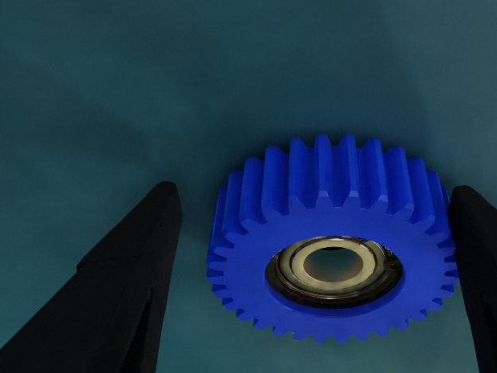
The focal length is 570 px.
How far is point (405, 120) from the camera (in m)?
0.133
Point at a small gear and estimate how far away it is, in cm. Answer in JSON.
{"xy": [269, 287], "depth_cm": 14.9}
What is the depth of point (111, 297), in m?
0.103
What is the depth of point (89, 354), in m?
0.093
